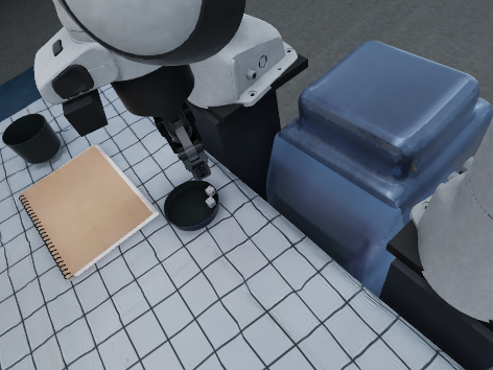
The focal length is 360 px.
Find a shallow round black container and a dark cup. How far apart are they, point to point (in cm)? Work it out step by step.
Shallow round black container: at (186, 211), depth ≈ 52.6 cm
Dark cup: at (31, 142), depth ≈ 59.4 cm
Gap across the image ≈ 28.5 cm
Depth gap = 59.4 − 52.6 = 6.8 cm
Total distance = √(gap across the image² + depth gap²) = √(28.5² + 6.8²) = 29.3 cm
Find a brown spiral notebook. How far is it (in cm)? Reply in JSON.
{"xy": [75, 230], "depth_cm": 53.5}
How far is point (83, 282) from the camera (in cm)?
49.2
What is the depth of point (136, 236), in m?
0.521
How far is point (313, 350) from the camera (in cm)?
39.3
